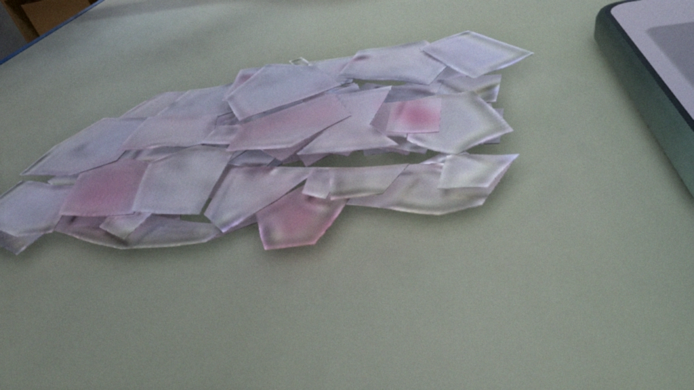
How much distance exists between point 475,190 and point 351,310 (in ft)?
0.120

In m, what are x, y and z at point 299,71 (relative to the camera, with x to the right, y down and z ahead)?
(-0.014, -0.037, 0.142)

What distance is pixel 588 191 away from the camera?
97mm

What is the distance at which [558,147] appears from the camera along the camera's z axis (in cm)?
11.0

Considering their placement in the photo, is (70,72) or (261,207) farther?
(70,72)

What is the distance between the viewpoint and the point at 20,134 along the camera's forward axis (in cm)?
18.5

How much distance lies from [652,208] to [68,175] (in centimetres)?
14.4

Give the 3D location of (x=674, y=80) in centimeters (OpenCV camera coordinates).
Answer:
(7.3, -2.5, 10.4)

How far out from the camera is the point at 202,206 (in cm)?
10.7

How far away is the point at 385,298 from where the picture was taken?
3.43 inches

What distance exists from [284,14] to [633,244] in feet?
0.653

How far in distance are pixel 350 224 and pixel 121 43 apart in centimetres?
21.4

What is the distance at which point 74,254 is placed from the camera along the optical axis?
0.385ft

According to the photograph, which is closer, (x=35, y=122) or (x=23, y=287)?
(x=23, y=287)

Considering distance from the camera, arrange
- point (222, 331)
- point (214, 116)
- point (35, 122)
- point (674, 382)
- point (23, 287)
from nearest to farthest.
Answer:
point (674, 382), point (222, 331), point (23, 287), point (214, 116), point (35, 122)

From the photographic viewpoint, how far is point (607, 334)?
2.87 inches

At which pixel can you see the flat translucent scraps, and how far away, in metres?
[298, 135], 0.115 metres

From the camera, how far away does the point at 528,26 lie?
0.166 metres
